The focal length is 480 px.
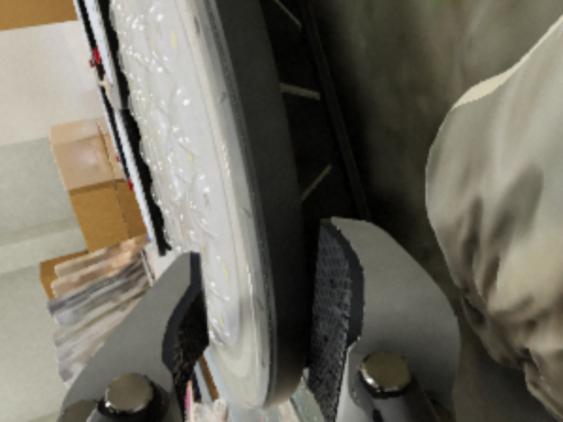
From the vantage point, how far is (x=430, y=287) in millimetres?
85

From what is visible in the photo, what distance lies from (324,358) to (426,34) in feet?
0.25

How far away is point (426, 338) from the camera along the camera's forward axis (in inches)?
3.26

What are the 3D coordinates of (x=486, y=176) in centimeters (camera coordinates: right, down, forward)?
(3.3, -0.5, 7.9)

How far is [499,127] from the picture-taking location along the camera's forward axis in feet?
0.25

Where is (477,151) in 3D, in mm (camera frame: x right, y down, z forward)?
(33, -9, 83)

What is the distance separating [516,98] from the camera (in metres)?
0.07

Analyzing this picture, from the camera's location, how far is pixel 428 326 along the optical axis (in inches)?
3.25

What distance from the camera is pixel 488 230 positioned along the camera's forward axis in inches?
3.14

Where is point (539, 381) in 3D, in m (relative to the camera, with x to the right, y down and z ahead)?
(0.047, 0.031, 0.086)

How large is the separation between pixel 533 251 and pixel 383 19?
7.8 cm

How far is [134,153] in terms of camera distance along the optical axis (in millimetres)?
491

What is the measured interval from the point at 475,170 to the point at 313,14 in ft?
0.31

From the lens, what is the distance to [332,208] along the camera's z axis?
0.486 ft

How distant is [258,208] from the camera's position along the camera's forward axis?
0.325ft

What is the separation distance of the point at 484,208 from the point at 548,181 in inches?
0.61
